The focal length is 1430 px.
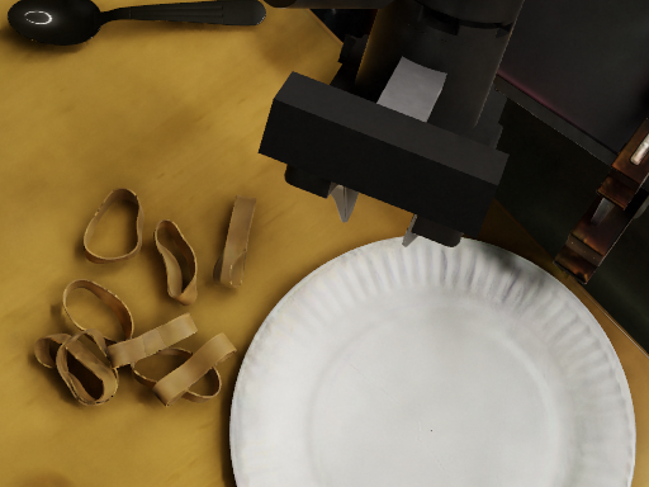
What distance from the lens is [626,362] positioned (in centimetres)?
82.8

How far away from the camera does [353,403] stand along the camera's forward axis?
0.819m

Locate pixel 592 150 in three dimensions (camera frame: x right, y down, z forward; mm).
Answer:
(139, -48, 739)

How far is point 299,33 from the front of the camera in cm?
89.7

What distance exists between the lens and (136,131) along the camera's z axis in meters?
0.877

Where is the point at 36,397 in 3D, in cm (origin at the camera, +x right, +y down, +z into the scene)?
(-16.6, 8.9, 82.5)

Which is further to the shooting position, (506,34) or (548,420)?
(548,420)

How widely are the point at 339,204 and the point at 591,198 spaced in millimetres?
991

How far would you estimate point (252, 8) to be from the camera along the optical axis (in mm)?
899

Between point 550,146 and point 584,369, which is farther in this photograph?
point 550,146

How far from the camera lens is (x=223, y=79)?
0.888 metres

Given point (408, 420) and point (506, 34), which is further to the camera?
point (408, 420)

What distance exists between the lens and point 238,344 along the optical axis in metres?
0.834

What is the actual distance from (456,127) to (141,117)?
31.9cm

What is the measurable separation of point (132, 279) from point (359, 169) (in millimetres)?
333

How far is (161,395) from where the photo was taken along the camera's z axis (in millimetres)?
800

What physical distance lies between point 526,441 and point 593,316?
3.39 inches
